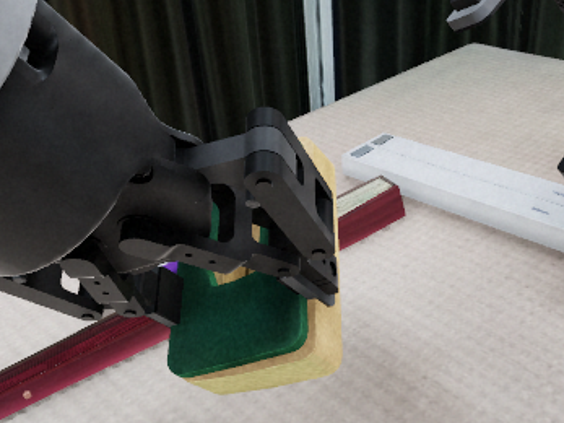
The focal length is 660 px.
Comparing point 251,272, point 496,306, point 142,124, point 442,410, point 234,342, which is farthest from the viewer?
point 496,306

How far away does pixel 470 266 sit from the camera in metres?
0.47

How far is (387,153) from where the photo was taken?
586 millimetres

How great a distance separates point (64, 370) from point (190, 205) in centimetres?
23.6

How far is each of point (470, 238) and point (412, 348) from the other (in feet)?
0.43

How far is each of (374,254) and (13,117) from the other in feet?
1.20

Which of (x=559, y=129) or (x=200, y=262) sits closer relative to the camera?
(x=200, y=262)

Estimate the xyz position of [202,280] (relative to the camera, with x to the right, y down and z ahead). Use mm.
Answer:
(-36, 31, 297)

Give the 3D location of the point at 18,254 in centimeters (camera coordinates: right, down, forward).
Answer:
(-7.1, 1.2, 18.1)

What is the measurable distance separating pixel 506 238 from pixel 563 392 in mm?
156

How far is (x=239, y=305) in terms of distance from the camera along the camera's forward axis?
0.28 metres

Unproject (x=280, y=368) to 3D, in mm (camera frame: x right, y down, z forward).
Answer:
(-1, 63, 267)

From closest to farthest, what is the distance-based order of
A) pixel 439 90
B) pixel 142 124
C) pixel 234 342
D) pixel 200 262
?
pixel 142 124 < pixel 200 262 < pixel 234 342 < pixel 439 90

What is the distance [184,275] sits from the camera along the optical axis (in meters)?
0.30

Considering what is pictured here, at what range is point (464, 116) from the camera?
27.49 inches

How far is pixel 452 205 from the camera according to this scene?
0.53m

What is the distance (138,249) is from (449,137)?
19.61 inches

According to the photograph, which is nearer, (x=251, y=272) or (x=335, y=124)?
(x=251, y=272)

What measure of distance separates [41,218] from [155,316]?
11.9cm

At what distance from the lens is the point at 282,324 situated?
26.4cm

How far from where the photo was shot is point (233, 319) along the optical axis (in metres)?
0.28

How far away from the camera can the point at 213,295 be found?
29.0cm

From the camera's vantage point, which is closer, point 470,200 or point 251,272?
point 251,272
